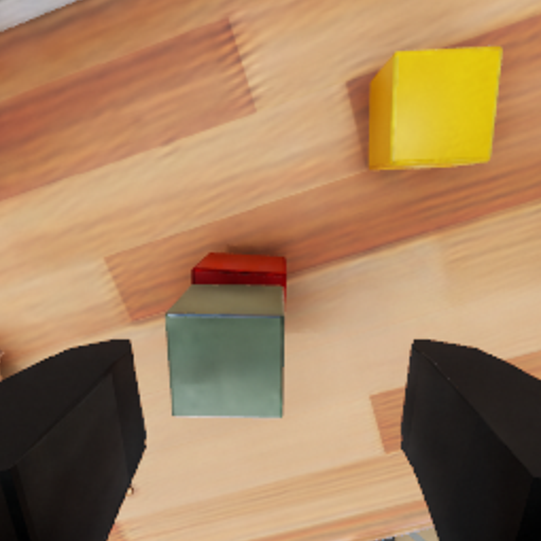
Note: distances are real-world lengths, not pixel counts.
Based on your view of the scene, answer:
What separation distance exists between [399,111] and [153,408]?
0.482ft

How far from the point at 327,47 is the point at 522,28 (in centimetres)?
6.4

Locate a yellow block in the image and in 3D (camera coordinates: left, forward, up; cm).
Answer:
(410, 121), at (-3.9, 10.7, 4.0)

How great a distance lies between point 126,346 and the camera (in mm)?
67

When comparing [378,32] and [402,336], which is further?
[402,336]

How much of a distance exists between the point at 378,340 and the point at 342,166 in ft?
0.230

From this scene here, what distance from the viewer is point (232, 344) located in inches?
3.63

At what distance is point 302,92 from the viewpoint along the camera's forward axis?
13.5 centimetres

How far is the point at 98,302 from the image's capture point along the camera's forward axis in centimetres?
15.3

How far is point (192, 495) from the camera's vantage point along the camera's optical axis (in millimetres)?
172

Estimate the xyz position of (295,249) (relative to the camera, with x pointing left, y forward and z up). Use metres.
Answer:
(-0.010, 0.146, 0.007)

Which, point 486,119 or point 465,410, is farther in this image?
point 486,119

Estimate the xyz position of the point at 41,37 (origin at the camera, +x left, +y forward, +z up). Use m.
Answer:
(0.076, 0.134, 0.076)

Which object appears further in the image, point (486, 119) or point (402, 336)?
point (402, 336)

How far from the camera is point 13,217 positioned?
14.7 centimetres

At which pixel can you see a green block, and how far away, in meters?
(240, 353), 0.093 meters

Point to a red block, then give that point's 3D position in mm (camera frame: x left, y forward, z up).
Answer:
(255,272), at (4, 118, -2)

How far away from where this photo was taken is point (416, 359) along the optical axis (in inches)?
2.54

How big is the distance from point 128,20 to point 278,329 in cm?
11.5

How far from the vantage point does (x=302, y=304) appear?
150 mm
